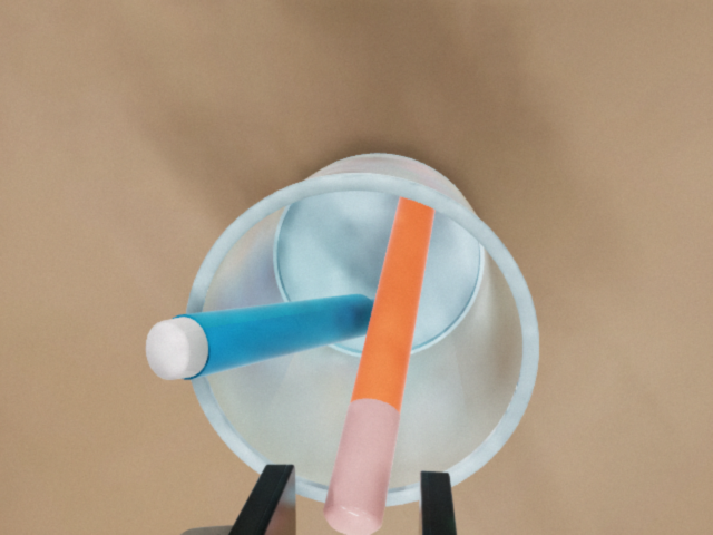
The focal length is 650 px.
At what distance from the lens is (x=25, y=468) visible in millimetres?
294

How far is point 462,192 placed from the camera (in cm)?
24.6

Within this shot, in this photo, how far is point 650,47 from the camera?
227 mm

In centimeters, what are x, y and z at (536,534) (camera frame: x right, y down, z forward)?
(7.8, 11.6, 28.0)

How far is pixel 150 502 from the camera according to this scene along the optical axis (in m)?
0.293

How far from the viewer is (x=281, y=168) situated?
0.249 m

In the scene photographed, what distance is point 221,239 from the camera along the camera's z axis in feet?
0.507

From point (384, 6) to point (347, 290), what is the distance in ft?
0.350

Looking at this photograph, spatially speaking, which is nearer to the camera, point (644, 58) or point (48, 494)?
point (644, 58)

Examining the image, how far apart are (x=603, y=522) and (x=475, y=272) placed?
125 mm

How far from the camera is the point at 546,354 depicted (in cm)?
25.9

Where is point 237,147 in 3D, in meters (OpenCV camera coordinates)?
(-0.046, -0.046, 0.248)

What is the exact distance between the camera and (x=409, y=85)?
237mm

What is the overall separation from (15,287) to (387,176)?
0.644 feet

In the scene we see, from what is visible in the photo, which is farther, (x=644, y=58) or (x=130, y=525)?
(x=130, y=525)

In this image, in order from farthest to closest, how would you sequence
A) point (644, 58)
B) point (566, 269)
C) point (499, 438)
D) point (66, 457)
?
point (66, 457), point (566, 269), point (644, 58), point (499, 438)

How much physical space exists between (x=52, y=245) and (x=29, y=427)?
0.086m
